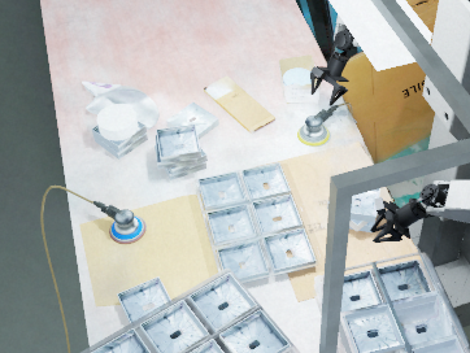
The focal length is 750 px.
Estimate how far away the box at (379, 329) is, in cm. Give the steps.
Physical size ≈ 14.3 cm
Opposite edges: (349, 337), (397, 325)
Size in the image = √((397 - 349)² + (337 - 325)²) = 49 px
Distance from the camera = focal length · physical size / size in the image = 750 · 14.3 / 49 = 218.9 cm
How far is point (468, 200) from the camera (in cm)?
197.4
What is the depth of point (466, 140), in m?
1.11
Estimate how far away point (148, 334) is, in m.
1.97
